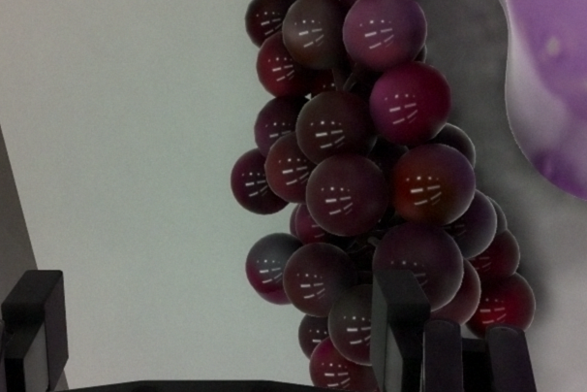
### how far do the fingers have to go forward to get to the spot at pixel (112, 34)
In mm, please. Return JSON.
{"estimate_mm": 208}

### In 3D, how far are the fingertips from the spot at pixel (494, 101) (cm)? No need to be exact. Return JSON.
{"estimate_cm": 11}

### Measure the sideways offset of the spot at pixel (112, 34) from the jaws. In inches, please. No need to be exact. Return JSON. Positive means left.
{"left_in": 2}

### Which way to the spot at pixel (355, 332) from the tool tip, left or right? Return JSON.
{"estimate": "right"}

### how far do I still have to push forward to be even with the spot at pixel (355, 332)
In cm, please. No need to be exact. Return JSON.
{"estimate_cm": 2}

